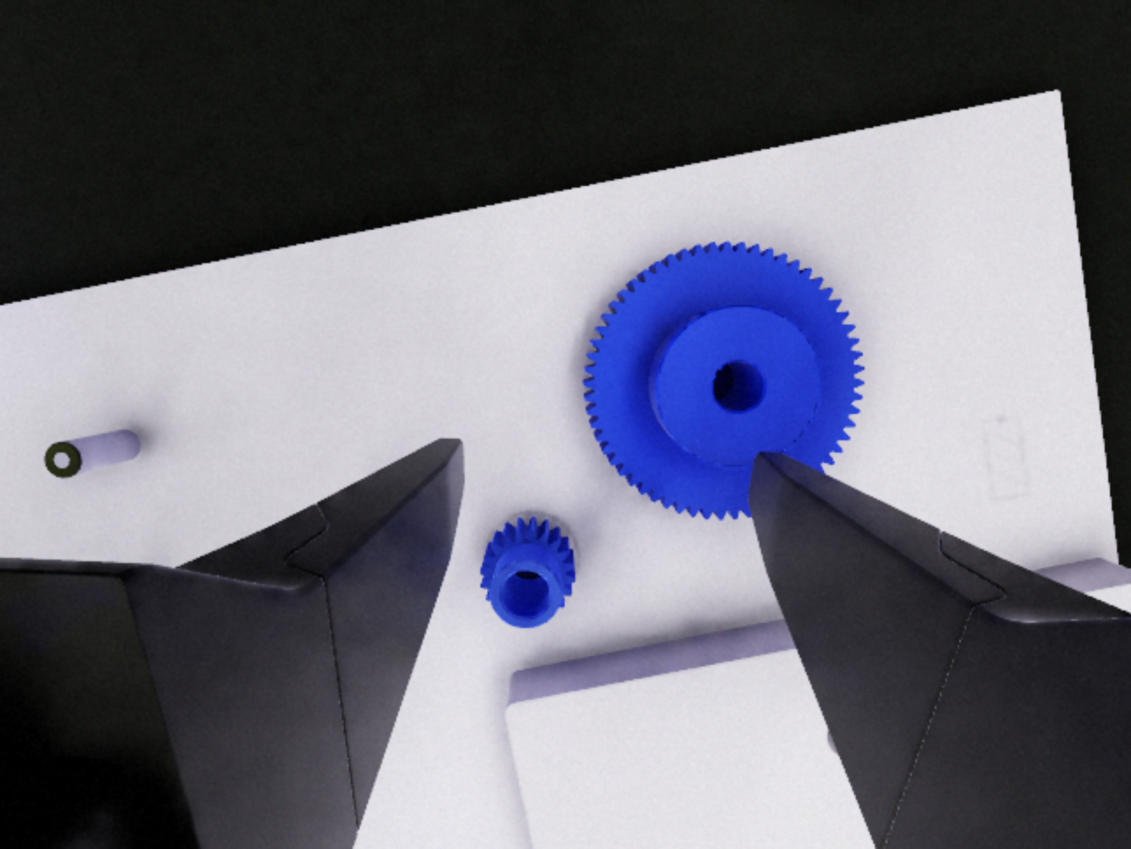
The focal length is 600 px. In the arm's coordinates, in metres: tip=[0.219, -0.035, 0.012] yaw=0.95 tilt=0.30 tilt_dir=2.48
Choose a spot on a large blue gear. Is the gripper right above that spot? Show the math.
Large blue gear: pixel (658, 406)
Going straight down, the gripper lands at: (594, 441)
Gap right in the image ≈ 0.011 m
Gap up in the image ≈ 0.012 m
Image right, in the arm's axes = (cos(yaw), sin(yaw)) = (cos(0.95), sin(0.95)) = (0.582, 0.813)
Image up, in the arm's axes = (-sin(yaw), cos(yaw)) = (-0.813, 0.582)
Move = gap right · image right + gap up · image up = 0.011 · (0.582, 0.813) + 0.012 · (-0.813, 0.582) = (-0.003, 0.016) m
New position = tip + move = (0.219, -0.035) + (-0.003, 0.016) = (0.216, -0.019) m
Distance to move = √((-0.003)² + 0.016²) = 0.016 m
Lined up (within 0.02 m)? 0.016 < 0.02, so yes
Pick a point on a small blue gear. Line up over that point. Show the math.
Small blue gear: pixel (544, 548)
Going straight down, the gripper lands at: (594, 441)
Gap right in the image ≈ -0.011 m
Gap up in the image ≈ -0.023 m
Image right, in the arm's axes = (cos(yaw), sin(yaw)) = (cos(0.95), sin(0.95)) = (0.582, 0.813)
Image up, in the arm's axes = (-sin(yaw), cos(yaw)) = (-0.813, 0.582)
Move = gap right · image right + gap up · image up = -0.011 · (0.582, 0.813) + (-0.023) · (-0.813, 0.582) = (0.012, -0.022) m
New position = tip + move = (0.219, -0.035) + (0.012, -0.022) = (0.231, -0.057) m
Distance to move = √(0.012² + (-0.022)²) = 0.025 m
Already lined up (within 0.02 m)? 0.025 ≥ 0.02, so no
